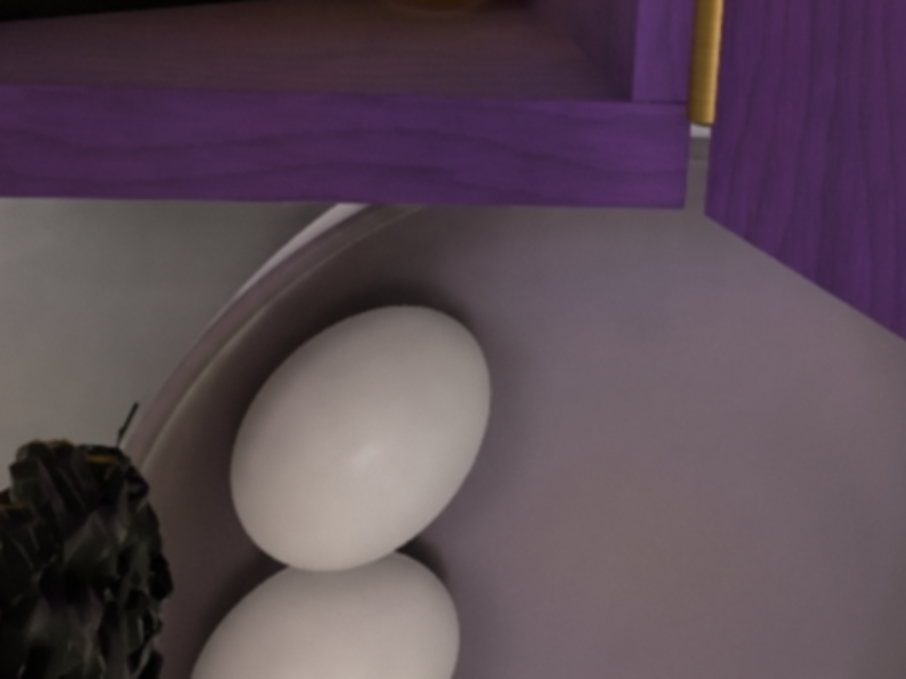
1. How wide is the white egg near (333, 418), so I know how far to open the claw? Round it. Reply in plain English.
In reality, the white egg near (333, 418) is 0.06m wide.
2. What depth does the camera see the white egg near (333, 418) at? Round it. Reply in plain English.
The estimated depth of the white egg near (333, 418) from the camera is 0.33m.
